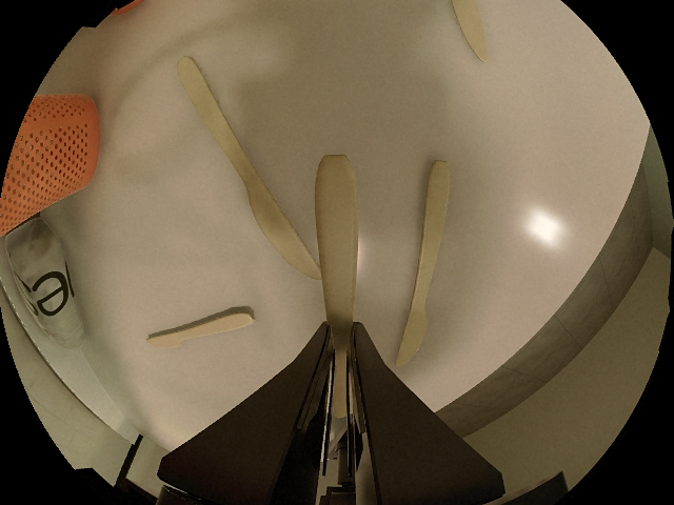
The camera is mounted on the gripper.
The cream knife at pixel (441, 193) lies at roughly 11.1 cm from the camera.
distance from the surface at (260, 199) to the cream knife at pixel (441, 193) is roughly 9.4 cm
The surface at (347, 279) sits 8.0 cm from the camera.
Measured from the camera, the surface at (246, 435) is 3.2 cm away.
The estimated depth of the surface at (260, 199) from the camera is 11.7 cm.
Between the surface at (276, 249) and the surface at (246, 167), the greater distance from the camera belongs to the surface at (276, 249).
